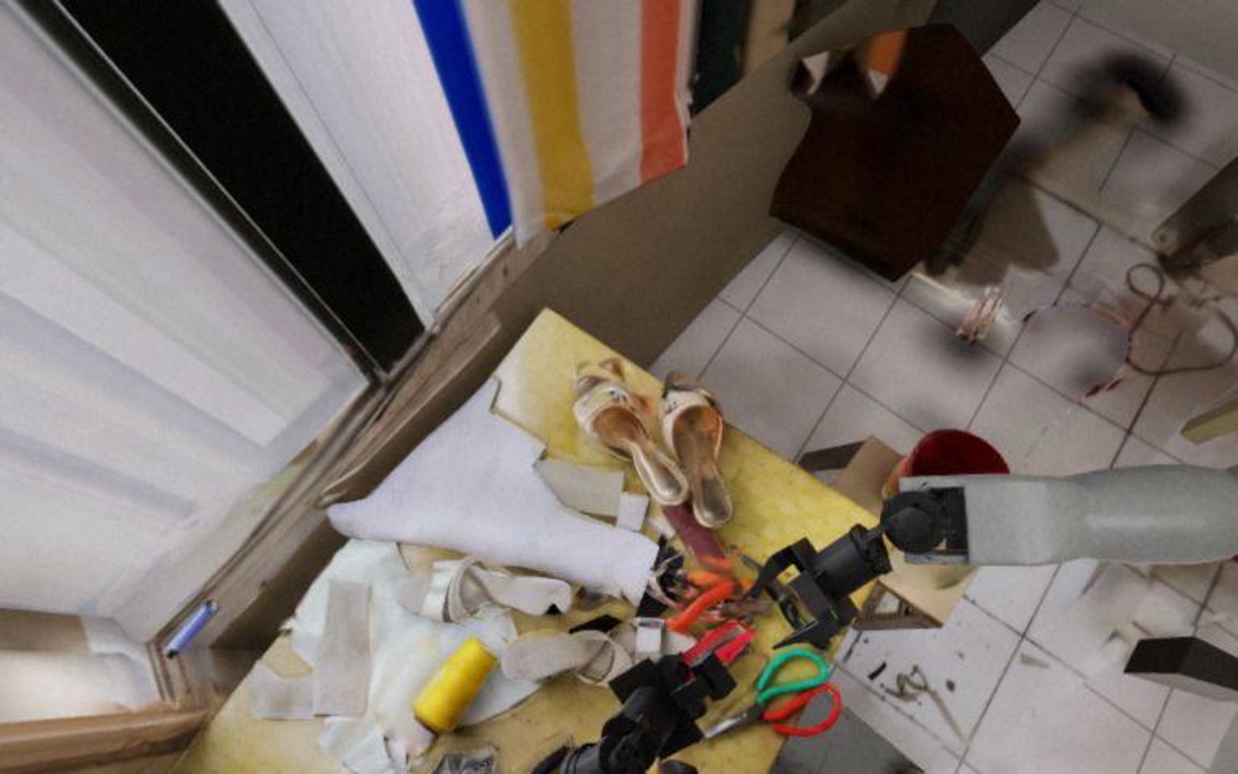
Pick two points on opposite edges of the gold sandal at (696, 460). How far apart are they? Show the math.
Physical size: about 24.2 cm
Opposite edges: (687, 378), (704, 527)
Size in pixels = sqrt((704 - 687)^2 + (527 - 378)^2) = 150 px
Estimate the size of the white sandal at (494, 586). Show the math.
Physical size: about 26.3 cm
Opposite edges: (393, 595), (563, 581)
Size in pixels = sqrt((563 - 393)^2 + (595 - 581)^2) = 171 px
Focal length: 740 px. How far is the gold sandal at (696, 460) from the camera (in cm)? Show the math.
Depth = focal length * physical size / size in pixels = 740 * 24.2 / 150 = 119.4 cm
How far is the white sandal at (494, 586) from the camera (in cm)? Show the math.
Depth = focal length * physical size / size in pixels = 740 * 26.3 / 171 = 113.8 cm
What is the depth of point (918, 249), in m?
1.927
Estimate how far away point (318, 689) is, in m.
1.067
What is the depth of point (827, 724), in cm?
103.0
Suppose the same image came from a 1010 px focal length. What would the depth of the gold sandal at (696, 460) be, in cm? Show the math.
Depth = focal length * physical size / size in pixels = 1010 * 24.2 / 150 = 162.9 cm
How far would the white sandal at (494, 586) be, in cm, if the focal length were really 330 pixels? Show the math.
Depth = focal length * physical size / size in pixels = 330 * 26.3 / 171 = 50.8 cm
